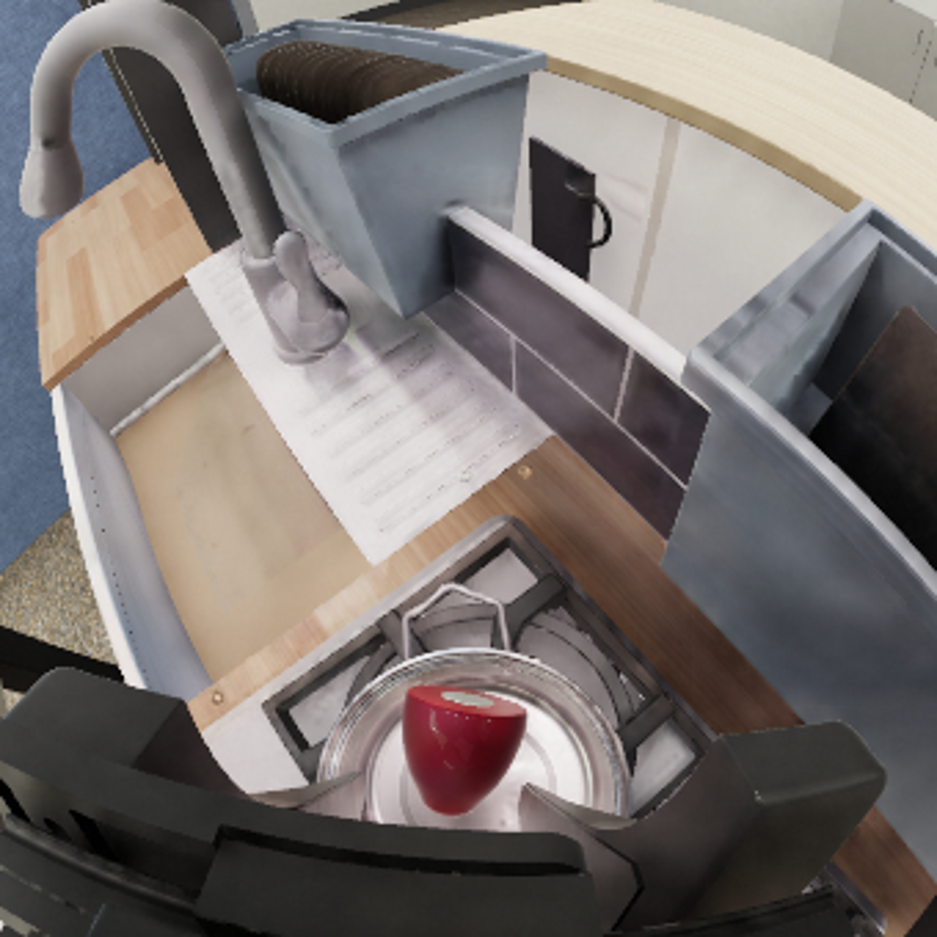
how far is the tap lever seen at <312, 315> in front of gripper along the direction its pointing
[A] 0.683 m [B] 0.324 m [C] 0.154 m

[C]

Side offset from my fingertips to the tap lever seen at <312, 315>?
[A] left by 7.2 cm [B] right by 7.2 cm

[A]

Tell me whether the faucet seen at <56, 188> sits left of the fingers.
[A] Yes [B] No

[A]

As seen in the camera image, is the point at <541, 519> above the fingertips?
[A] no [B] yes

[B]

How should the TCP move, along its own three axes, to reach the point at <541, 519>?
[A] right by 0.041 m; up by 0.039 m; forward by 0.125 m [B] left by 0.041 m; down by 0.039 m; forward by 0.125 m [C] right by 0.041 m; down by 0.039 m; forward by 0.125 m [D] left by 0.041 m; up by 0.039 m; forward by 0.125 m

[A]

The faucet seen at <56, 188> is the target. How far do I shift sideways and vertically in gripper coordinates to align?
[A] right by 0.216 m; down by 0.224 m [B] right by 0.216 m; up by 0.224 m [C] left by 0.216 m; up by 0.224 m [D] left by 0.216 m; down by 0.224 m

[C]

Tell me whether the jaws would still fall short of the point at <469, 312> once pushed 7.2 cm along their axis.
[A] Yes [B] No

[A]

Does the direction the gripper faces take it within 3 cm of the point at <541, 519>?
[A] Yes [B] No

[B]

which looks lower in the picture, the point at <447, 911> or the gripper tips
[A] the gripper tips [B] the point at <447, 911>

[B]

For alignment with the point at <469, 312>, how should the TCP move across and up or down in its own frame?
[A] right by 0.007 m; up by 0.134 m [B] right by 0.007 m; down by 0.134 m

[A]

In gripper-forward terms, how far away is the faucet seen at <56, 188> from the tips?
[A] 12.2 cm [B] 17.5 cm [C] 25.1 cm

[A]

